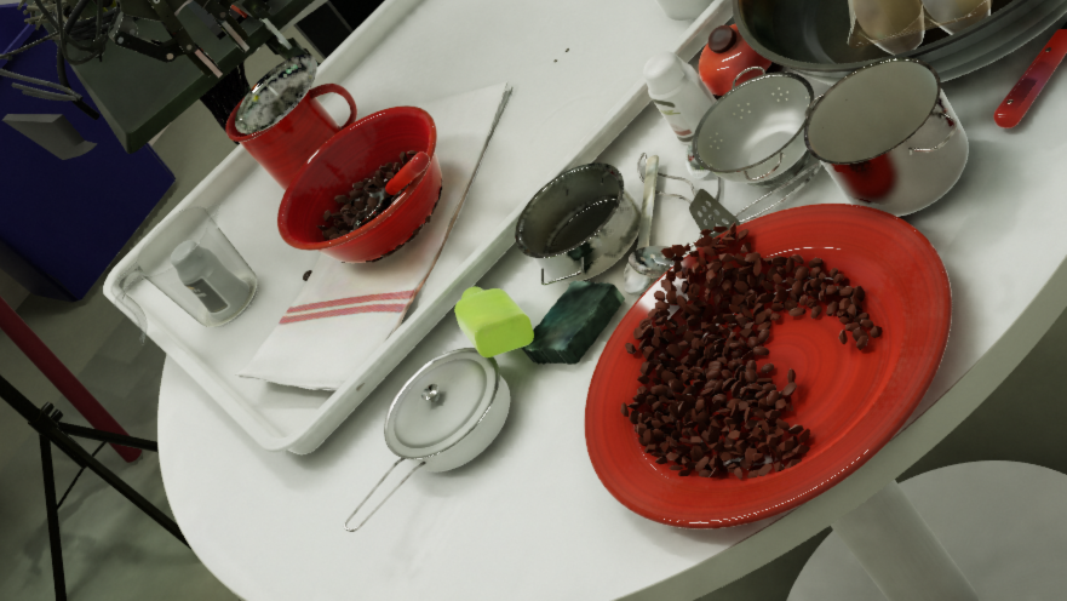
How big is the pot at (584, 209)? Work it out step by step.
Real size ≈ 8.9 cm
Edge pixels: (529, 256), (628, 192)
Size in the image = √((628 - 529)² + (256 - 192)²) = 118 px
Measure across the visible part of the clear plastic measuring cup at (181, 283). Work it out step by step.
Real size ≈ 9.4 cm
Edge pixels: (154, 231), (202, 324)
Size in the image = √((202 - 154)² + (324 - 231)²) = 105 px
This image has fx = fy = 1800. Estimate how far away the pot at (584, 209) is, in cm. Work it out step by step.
Depth = focal length · real size / size in the image = 1800 · 8.9 / 118 = 135.8 cm
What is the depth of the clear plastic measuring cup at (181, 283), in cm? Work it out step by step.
Depth = focal length · real size / size in the image = 1800 · 9.4 / 105 = 161.1 cm
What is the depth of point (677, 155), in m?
1.395
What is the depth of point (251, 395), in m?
1.498
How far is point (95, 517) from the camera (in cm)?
291.2
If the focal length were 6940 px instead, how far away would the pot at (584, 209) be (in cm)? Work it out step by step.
Depth = focal length · real size / size in the image = 6940 · 8.9 / 118 = 523.4 cm
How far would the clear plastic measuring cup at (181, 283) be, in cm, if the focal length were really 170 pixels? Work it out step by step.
Depth = focal length · real size / size in the image = 170 · 9.4 / 105 = 15.2 cm
